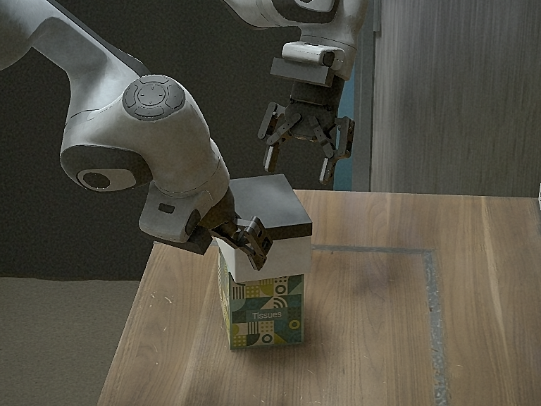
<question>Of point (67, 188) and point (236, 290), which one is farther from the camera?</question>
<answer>point (67, 188)</answer>
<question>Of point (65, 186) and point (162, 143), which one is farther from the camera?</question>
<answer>point (65, 186)</answer>
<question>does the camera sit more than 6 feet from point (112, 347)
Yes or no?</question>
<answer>Yes</answer>
